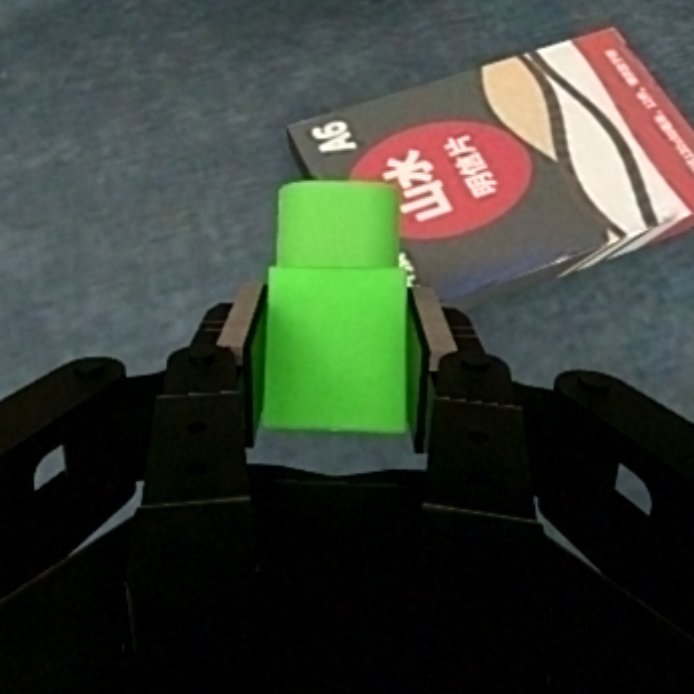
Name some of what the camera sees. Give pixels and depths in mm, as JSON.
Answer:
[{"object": "green block", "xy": [348, 273], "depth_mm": 149}]

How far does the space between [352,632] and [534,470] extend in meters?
0.06

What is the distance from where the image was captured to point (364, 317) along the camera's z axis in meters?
0.15

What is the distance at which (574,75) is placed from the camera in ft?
0.95

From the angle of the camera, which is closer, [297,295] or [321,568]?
[321,568]

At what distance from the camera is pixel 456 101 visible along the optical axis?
28.5cm

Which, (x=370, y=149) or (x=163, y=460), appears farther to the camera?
(x=370, y=149)

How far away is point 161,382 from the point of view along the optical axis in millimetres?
120

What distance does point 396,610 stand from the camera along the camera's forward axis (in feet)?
0.23

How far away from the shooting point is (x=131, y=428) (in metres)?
0.11

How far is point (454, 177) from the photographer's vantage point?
0.27 meters

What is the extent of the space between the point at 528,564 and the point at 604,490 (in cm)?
5.5

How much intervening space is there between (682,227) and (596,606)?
239 millimetres

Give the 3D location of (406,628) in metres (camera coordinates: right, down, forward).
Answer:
(0.005, 0.026, 0.069)

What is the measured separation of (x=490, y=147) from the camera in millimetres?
276

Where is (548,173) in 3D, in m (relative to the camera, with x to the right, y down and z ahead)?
(0.081, -0.071, 0.271)

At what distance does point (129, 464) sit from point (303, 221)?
0.07m
